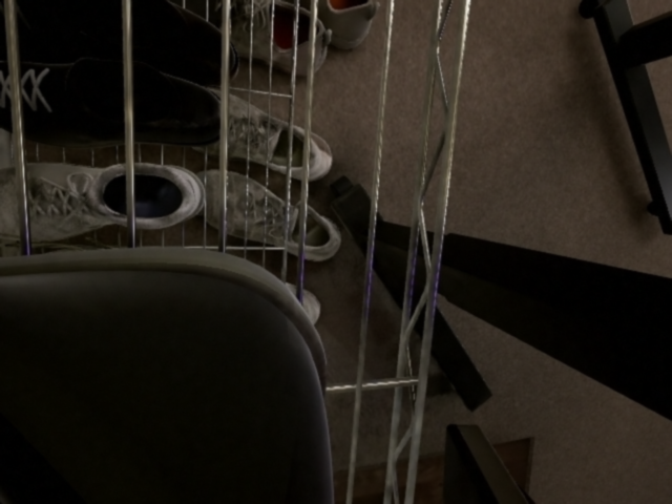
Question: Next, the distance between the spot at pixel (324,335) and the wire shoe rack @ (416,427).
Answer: Around 62.4 centimetres, point to point.

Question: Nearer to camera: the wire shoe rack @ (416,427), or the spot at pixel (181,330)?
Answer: That's the spot at pixel (181,330).

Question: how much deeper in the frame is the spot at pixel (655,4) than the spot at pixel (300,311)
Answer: Roughly 78.2 centimetres.

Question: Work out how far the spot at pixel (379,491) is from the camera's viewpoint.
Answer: About 90.5 centimetres.

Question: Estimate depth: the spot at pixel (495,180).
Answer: 84.2 centimetres.

